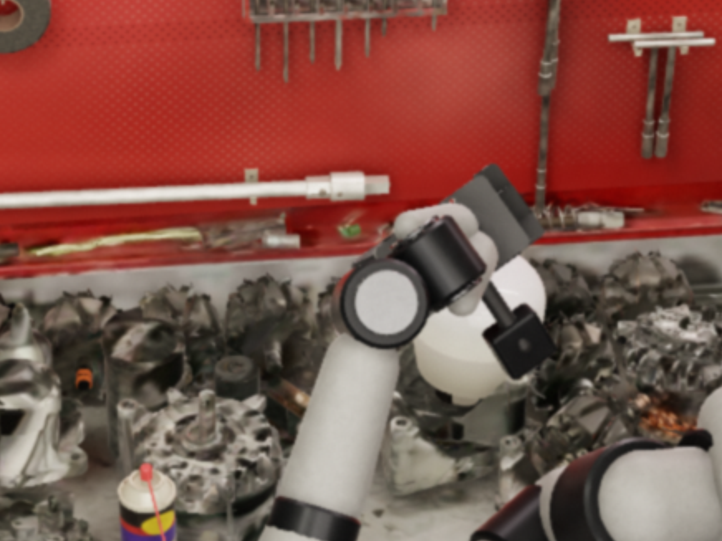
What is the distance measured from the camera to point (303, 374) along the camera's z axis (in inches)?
120.71

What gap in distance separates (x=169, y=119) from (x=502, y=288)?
0.358m

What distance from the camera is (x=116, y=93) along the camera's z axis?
292.0 cm

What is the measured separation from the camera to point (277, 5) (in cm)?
287.7

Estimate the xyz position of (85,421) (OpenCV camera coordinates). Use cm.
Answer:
(-26.2, 14.3, 300.4)

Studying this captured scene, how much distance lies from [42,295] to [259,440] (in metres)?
0.372

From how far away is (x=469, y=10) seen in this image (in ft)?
9.564

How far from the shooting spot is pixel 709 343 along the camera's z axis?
2.923 m

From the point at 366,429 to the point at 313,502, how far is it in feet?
0.206

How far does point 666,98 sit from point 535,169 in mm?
149

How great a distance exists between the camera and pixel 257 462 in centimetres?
275.5

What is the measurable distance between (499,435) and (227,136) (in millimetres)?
380

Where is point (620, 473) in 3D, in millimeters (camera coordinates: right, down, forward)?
(181, 142, 2206)

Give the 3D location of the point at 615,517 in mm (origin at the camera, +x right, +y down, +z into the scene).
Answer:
(177, 172, 2199)

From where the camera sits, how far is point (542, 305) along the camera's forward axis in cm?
287.0

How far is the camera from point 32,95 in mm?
2910

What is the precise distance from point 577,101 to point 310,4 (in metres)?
0.292

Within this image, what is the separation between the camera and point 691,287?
3174mm
